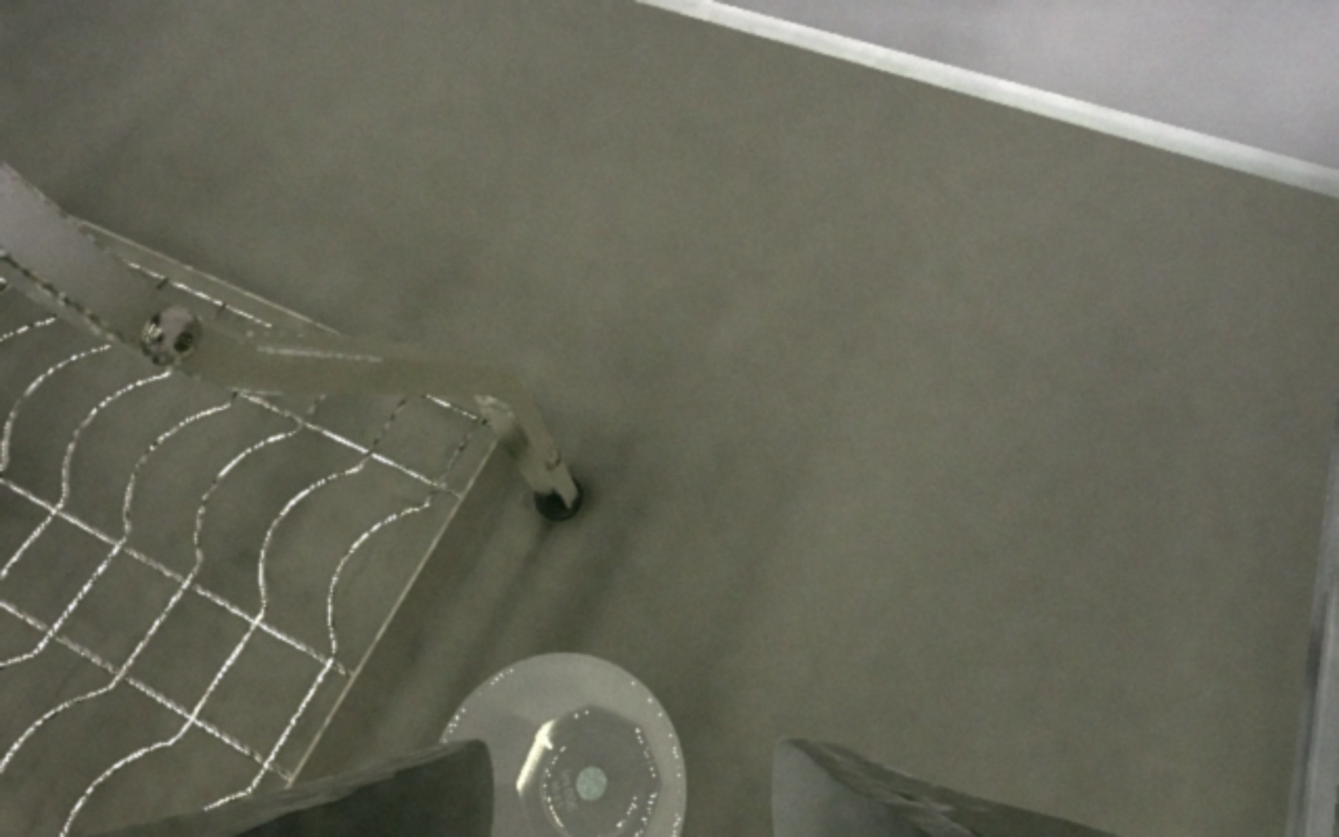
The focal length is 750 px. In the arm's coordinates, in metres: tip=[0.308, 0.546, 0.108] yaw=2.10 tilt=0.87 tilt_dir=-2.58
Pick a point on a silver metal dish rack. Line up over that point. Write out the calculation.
Silver metal dish rack: pixel (335, 363)
Spot straight below the gripper: (677, 753)
Offset right in the image ≈ -0.071 m
Offset up in the image ≈ 0.077 m
Image right, in the arm's axes = (cos(yaw), sin(yaw)) = (cos(2.10), sin(2.10)) = (-0.505, 0.863)
Image up, in the arm's axes = (-sin(yaw), cos(yaw)) = (-0.863, -0.505)
Move = offset right * image right + offset up * image up = -0.071 * (-0.505, 0.863) + 0.077 * (-0.863, -0.505) = (-0.031, -0.100) m
Goal = tip + move = (0.308, 0.546) + (-0.031, -0.100) = (0.277, 0.446) m
Length of the move = sqrt((-0.031)^2 + (-0.100)^2) = 0.105 m
Lined up to begin with (within 0.02 m)? 0.105 >= 0.02, so no
